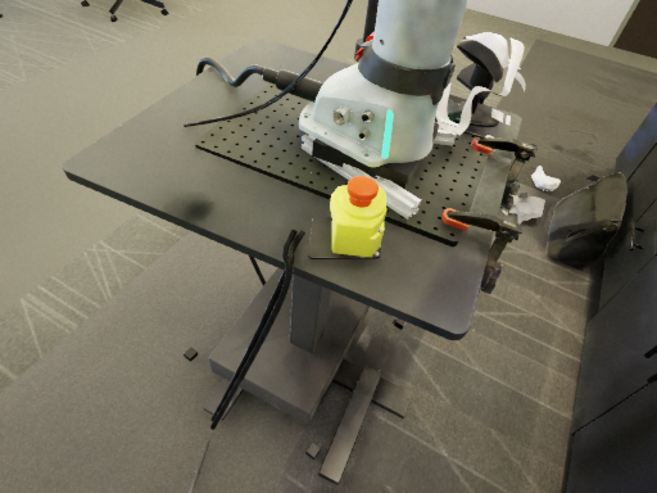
Depth estimate for point (173, 274), please.
=> 1.52 m
At what distance from the camera does point (642, 158) appear?
=> 1.75 m
Estimate, in the real 3D scene, the distance from the bag @ (601, 211) to point (374, 442).
=> 1.24 m
